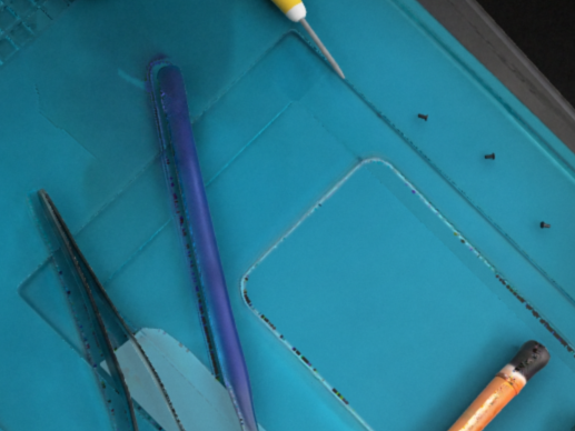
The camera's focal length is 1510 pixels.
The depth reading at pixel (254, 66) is 55 cm.
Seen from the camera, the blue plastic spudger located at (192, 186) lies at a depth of 53 cm.
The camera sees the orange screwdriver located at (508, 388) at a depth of 53 cm.
